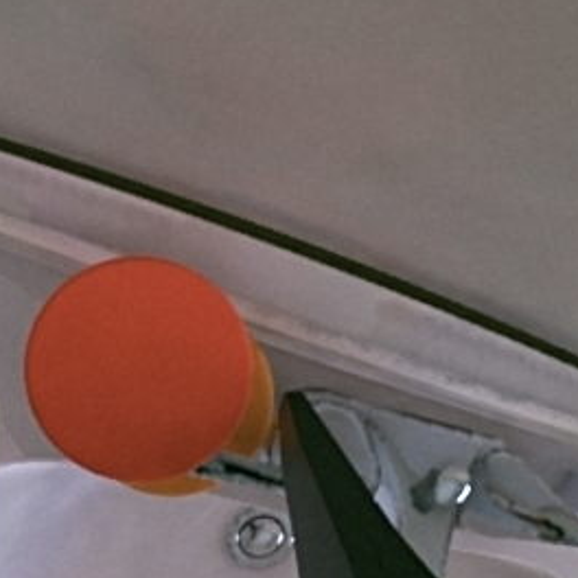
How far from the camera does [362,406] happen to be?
0.718 feet

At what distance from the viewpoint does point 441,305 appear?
0.603 feet

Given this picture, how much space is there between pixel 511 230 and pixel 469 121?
42 millimetres

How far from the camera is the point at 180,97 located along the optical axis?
0.290 feet

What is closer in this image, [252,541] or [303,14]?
[303,14]

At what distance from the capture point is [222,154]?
113 mm

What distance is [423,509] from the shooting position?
0.638ft

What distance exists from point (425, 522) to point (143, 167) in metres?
0.17

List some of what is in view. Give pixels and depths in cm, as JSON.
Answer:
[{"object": "tap lever", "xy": [515, 495], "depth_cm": 20.1}]

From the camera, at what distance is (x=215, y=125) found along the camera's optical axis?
98mm

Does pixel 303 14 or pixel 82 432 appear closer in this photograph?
pixel 303 14

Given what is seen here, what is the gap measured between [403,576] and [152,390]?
6.9 cm

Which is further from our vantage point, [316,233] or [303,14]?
[316,233]

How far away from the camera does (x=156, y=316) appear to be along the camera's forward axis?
0.11 metres

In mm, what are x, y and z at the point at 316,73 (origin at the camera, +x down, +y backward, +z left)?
(-31, -69, -5)

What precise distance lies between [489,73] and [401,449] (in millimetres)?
178

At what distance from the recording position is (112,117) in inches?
4.17

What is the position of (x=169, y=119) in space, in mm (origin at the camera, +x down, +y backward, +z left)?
(-36, -100, 24)
